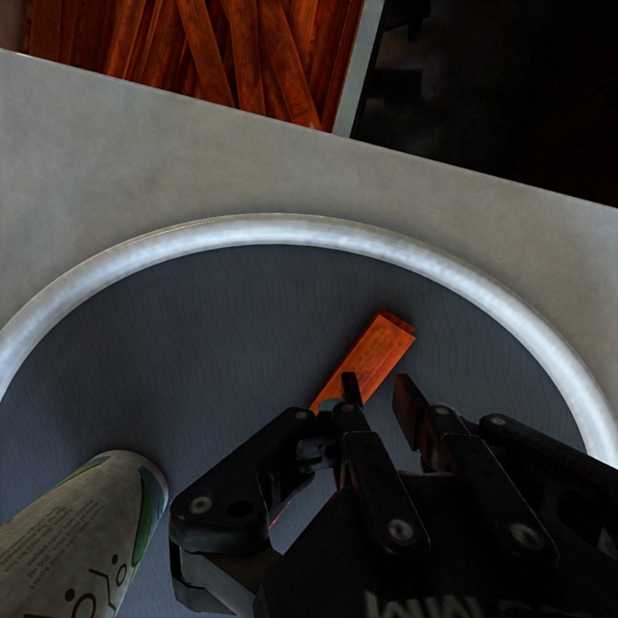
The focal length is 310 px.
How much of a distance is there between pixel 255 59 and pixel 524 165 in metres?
0.85

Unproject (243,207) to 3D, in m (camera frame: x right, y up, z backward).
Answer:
(-0.041, 0.063, -0.190)

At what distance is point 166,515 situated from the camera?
21.0cm

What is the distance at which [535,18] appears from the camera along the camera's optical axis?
0.89 m

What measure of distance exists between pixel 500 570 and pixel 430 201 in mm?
174

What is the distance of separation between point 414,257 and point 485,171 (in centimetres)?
104.4

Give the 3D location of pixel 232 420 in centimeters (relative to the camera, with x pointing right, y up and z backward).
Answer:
(-4.9, -7.0, -19.4)

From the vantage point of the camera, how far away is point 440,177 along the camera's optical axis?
0.599 ft

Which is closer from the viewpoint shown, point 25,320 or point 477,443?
point 477,443

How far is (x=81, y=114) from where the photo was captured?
0.596 feet

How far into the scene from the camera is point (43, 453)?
8.01 inches

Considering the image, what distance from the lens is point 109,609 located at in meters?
0.14

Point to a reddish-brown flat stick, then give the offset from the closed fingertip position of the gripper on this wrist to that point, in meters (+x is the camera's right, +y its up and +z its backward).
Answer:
(127, 20), offset (-0.204, 0.314, -0.120)

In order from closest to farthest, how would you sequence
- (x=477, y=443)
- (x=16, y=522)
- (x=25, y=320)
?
(x=477, y=443) → (x=16, y=522) → (x=25, y=320)

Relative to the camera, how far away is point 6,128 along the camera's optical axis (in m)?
0.18

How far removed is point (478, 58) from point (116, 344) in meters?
1.22

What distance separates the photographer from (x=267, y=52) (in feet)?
0.92

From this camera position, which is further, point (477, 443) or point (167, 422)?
point (167, 422)

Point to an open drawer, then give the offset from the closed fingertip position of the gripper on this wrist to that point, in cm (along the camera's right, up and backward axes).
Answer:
(373, 11), offset (1.2, 26.2, -5.7)
